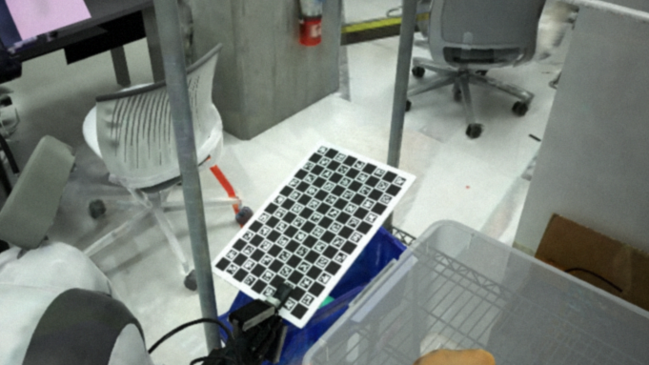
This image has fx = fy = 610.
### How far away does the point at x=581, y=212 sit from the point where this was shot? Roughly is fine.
1.8 m

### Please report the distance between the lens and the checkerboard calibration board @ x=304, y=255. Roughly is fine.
0.9 m

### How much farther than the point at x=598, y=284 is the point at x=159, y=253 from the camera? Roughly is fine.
0.5 m

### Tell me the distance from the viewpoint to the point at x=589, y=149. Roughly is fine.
1.7 m

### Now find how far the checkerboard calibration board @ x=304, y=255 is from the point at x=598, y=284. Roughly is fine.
1.2 m

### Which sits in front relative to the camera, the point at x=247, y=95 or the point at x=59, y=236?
the point at x=59, y=236

